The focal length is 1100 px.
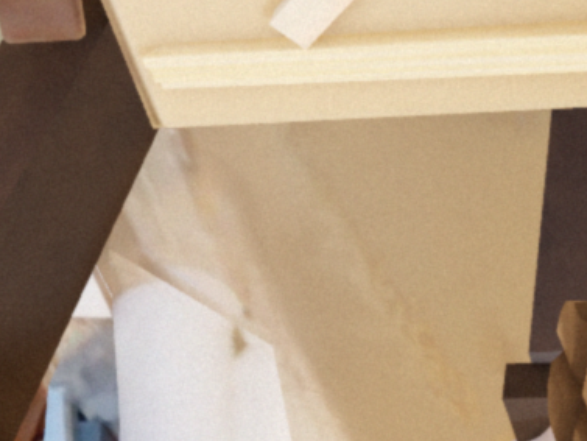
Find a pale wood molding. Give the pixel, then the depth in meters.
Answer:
(411, 49), 0.499 meters

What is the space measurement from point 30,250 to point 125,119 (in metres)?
0.227

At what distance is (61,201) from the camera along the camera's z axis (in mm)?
1038

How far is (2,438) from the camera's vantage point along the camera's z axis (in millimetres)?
928

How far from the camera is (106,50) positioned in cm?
113.6

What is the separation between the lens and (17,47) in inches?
46.18

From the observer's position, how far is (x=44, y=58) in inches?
44.62

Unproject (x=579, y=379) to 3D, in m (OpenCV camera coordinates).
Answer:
(0.031, 0.017, 0.120)

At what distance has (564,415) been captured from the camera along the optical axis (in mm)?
124

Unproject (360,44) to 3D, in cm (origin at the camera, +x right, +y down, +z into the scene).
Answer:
(3.1, -8.1, 50.5)

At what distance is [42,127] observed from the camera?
3.385 ft

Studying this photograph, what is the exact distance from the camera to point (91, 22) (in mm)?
1157
